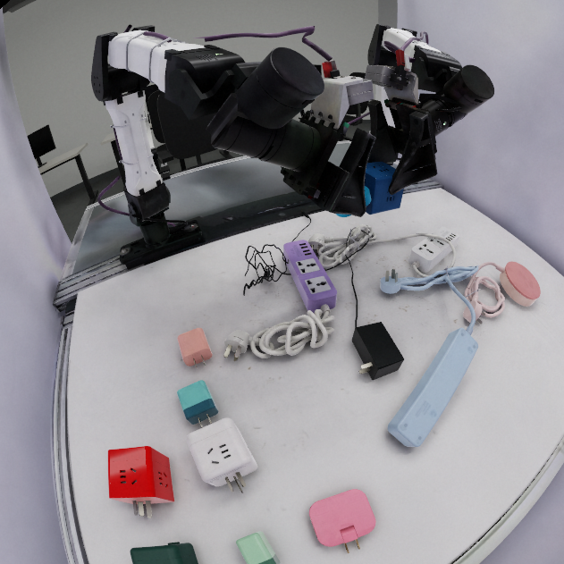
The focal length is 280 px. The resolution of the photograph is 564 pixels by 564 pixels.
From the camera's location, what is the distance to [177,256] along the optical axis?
23.38 inches

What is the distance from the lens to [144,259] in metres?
0.589

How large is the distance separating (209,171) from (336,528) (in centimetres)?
107.9

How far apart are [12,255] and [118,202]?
1.778ft

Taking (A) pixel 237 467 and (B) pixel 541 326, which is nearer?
(A) pixel 237 467

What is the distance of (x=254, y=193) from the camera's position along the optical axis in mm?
797

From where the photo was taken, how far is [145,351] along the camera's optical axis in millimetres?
412

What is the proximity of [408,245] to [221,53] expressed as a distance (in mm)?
518

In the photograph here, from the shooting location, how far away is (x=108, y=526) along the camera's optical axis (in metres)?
0.207

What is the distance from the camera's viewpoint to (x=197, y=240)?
62.3 cm

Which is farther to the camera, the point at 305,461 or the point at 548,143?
the point at 548,143

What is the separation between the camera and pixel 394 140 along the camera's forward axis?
1.278 feet

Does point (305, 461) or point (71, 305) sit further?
point (71, 305)

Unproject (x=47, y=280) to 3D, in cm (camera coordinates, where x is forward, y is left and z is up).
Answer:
(52.8, 57.5, 1.5)

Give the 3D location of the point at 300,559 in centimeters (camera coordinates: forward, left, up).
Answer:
(19.4, -1.7, -29.1)

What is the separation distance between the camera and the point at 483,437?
0.878 feet

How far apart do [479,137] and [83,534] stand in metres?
1.221
